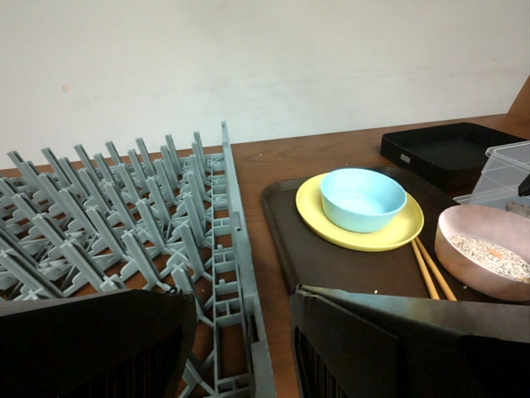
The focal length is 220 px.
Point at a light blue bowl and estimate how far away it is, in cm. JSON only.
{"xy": [369, 202], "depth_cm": 37.5}
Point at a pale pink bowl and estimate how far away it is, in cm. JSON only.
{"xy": [455, 219], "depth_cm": 30.1}
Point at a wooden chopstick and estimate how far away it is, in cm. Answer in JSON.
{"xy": [426, 279], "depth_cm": 25.8}
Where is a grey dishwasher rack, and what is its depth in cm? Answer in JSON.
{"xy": [155, 175], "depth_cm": 45.9}
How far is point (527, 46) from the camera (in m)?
0.620
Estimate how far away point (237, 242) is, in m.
0.192
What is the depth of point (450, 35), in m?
0.566
